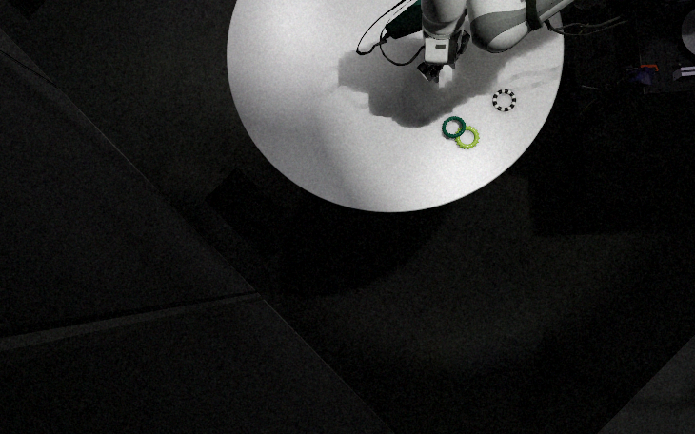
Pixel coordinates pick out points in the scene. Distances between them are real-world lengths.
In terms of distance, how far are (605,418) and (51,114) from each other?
2.679 m

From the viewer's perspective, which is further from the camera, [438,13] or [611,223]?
[611,223]

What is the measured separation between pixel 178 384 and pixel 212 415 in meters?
0.092

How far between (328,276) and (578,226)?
1.168 meters

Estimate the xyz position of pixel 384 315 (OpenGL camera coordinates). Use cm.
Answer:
(16.7, -46.2, -239.5)

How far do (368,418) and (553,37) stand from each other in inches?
62.87

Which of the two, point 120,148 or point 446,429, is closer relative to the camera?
point 446,429

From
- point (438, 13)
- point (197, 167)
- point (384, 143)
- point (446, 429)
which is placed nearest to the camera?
point (438, 13)

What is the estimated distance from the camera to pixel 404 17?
1.154m

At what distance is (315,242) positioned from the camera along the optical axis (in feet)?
8.005

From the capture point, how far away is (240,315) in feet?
5.933

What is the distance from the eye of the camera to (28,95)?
6.230 feet

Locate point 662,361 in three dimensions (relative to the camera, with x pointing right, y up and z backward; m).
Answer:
(1.383, -0.639, -2.351)

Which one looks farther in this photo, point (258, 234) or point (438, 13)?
point (258, 234)

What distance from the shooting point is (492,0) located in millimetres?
979

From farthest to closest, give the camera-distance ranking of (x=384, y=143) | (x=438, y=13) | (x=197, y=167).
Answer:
1. (x=197, y=167)
2. (x=384, y=143)
3. (x=438, y=13)

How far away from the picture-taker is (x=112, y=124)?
252.8 cm

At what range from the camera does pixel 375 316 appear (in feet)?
7.857

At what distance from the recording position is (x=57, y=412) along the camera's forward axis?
0.631 meters

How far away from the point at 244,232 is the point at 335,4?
1298mm

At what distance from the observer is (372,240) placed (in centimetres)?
243.6

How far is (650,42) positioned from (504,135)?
455 mm

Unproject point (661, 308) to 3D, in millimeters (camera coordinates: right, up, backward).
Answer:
(1390, -412, -2377)
